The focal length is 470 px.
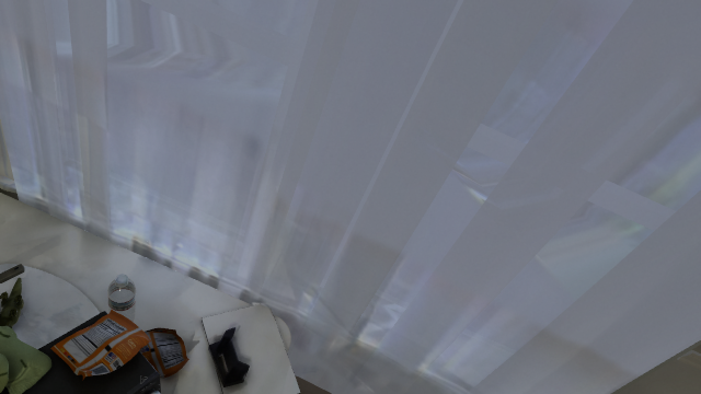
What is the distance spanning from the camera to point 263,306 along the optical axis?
56.16 inches

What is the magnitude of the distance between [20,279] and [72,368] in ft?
1.350

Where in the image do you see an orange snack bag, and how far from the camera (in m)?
(123, 340), 1.001 m

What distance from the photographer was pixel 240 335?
52.77 inches

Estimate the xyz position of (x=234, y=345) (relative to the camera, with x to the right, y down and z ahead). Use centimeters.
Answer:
(-32.3, 41.4, 131.5)

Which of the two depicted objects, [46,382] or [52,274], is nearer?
[46,382]

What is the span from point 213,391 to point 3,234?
0.747 meters

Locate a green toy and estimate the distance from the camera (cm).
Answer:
(16,302), 115.9 cm

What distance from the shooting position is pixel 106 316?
1.054 metres

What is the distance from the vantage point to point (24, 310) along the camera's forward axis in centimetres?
120.6

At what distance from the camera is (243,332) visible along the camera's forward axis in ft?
4.430

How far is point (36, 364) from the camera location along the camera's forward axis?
3.062ft

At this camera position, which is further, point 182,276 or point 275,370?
point 182,276

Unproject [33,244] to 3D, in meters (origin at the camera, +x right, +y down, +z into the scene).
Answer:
(-0.900, 0.135, 1.338)

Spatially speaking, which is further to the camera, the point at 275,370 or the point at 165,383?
the point at 275,370

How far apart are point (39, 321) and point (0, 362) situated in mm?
355

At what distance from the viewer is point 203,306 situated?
4.496ft

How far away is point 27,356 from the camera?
933 millimetres

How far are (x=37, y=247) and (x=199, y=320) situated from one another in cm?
50.2
